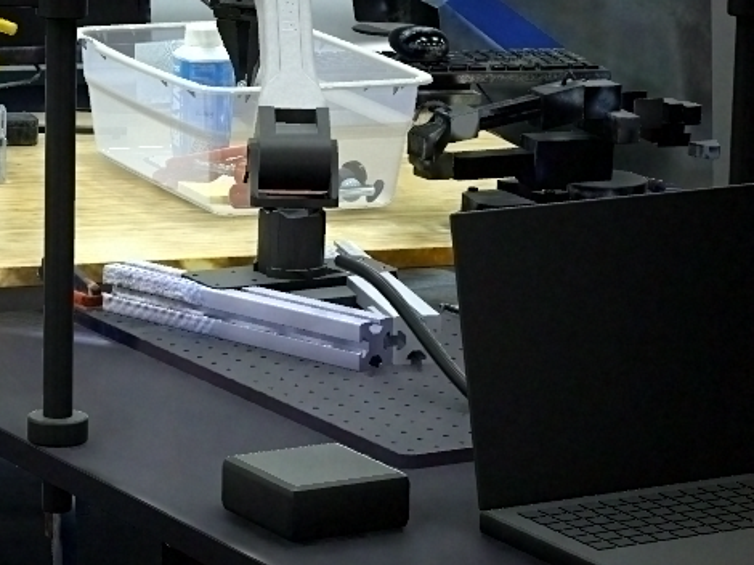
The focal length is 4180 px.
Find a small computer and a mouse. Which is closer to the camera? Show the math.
Small computer: at (268, 487), depth ≈ 321.7 cm
Mouse: at (429, 40), depth ≈ 482.7 cm
Compare the depths: 321.7 < 482.7
Answer: small computer
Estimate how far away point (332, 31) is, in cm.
546.8
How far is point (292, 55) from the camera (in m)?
3.899
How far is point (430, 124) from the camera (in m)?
4.243
